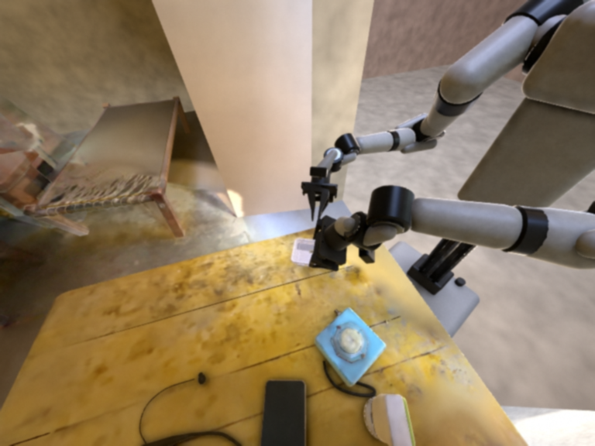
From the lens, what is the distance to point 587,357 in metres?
1.038

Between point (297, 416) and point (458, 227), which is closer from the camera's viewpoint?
point (458, 227)

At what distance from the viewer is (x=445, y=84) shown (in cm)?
44.7

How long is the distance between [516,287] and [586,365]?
0.395m

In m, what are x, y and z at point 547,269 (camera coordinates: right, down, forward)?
(1.552, 0.291, 1.331)

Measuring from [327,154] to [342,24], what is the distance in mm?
753

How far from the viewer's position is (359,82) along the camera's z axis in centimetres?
113.9

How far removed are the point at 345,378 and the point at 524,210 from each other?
14.76 inches

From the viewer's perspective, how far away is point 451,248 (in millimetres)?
851

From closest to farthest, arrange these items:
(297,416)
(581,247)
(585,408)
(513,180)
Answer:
(581,247)
(297,416)
(513,180)
(585,408)

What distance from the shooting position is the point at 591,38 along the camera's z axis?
1.048 feet

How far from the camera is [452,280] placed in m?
1.110

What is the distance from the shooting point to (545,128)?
0.419 metres

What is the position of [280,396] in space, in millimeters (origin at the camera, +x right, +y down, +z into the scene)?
(-31, 320, 394)

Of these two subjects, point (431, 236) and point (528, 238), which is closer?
point (528, 238)

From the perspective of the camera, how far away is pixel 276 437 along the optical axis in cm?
36.1

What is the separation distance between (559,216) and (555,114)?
299mm
